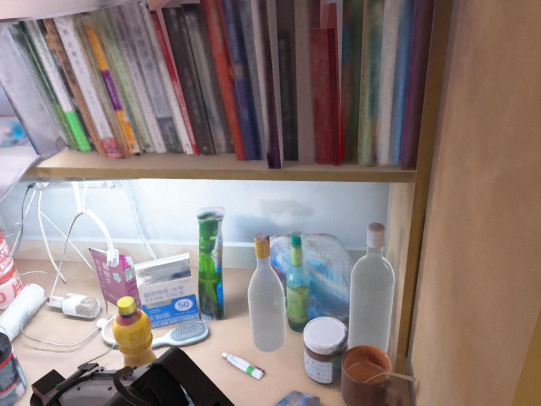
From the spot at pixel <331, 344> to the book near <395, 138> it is 41.5 cm.
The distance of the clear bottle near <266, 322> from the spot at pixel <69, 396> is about 48.5 cm.
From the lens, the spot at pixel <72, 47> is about 77.8 cm away.
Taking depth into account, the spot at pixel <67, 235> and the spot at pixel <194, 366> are 70.1 cm apart.
